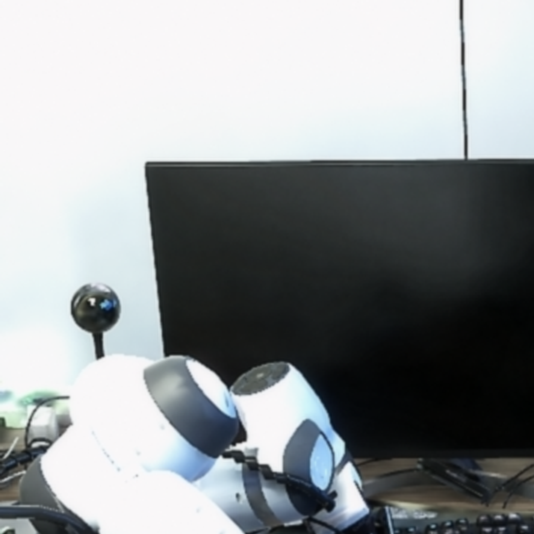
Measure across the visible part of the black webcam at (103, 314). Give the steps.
Physical size ≈ 5.7 cm
Edges: (81, 328), (120, 305)
Apparent size = √((120 - 81)² + (328 - 305)²) = 45 px
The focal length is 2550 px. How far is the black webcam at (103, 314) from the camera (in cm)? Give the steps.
Distance from the camera = focal length · physical size / apparent size = 2550 · 5.7 / 45 = 323.0 cm
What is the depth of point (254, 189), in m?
3.127
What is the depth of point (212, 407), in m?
2.307
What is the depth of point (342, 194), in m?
3.125
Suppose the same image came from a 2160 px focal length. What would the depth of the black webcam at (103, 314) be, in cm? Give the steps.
Distance from the camera = focal length · physical size / apparent size = 2160 · 5.7 / 45 = 273.6 cm
